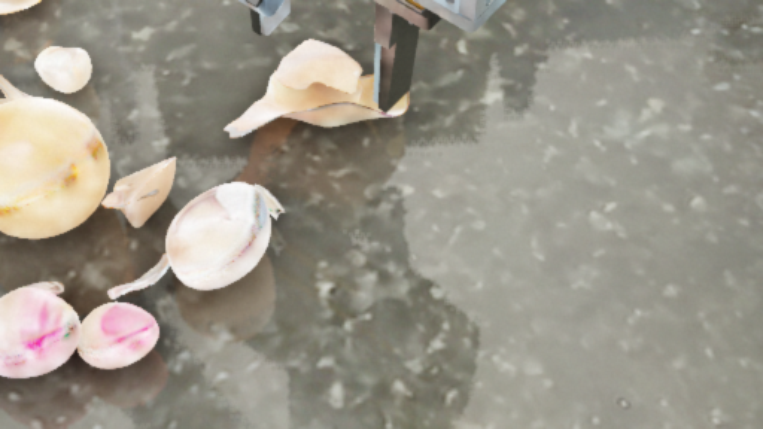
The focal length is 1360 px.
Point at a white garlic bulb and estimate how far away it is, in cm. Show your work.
Position in the image: (206, 252)
Endpoints: (190, 201), (254, 265)
Size in the image = √((254 - 190)² + (265 - 201)²) = 91 px
Actual size ≈ 3.4 cm
Depth = focal length · actual size / size in the image = 1360 · 3.4 / 91 = 50.8 cm
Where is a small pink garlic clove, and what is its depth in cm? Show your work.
Position in the image: (125, 338)
Endpoints: (114, 367), (124, 302)
Size in the image = √((124 - 114)² + (367 - 302)²) = 66 px
Actual size ≈ 2.4 cm
Depth = focal length · actual size / size in the image = 1360 · 2.4 / 66 = 49.5 cm
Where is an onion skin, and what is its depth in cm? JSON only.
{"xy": [309, 93], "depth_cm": 57.1}
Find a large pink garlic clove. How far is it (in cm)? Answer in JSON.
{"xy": [32, 318], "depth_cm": 46.8}
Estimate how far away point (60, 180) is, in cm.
48.7
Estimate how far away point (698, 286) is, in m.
0.523
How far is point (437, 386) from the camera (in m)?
0.494
